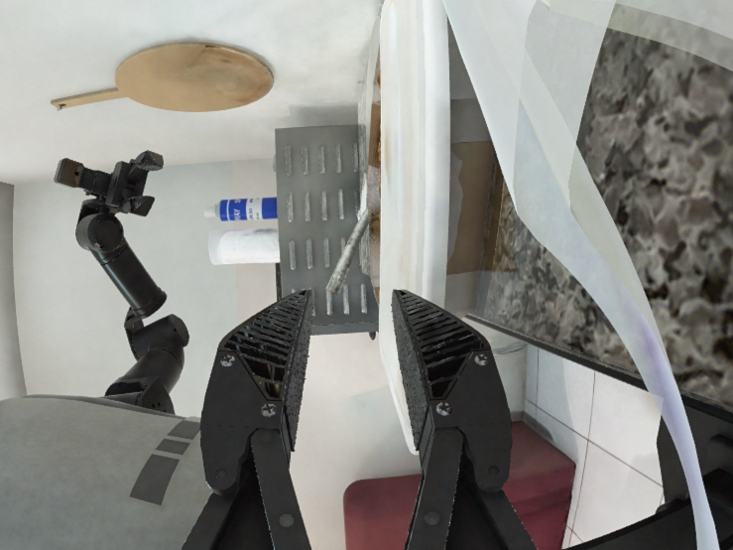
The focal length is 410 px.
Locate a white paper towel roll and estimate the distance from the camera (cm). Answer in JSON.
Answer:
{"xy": [225, 253], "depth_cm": 113.6}

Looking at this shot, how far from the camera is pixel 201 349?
69.30 inches

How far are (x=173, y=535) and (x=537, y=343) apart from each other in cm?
28.4

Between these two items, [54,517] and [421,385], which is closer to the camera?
[421,385]

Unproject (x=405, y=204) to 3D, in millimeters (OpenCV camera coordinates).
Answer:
(25, -45, 262)

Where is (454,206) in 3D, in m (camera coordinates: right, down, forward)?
(0.054, -0.041, 0.245)

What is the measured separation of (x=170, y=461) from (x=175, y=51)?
0.781m

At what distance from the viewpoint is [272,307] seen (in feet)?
0.508

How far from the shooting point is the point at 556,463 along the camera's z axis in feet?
4.697

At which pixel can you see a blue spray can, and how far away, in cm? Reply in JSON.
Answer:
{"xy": [226, 210], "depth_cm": 112.4}

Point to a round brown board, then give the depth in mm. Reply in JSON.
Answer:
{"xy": [231, 83], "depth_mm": 905}

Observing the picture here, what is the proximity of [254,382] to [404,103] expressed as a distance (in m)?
0.202

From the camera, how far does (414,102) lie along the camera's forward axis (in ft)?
0.727

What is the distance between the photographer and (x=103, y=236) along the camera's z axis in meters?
0.658

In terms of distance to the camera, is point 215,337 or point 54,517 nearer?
point 54,517

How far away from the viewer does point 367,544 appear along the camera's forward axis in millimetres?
1572

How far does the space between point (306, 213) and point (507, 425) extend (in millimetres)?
1058

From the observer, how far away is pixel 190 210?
5.671ft

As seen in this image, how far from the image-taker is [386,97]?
317 mm
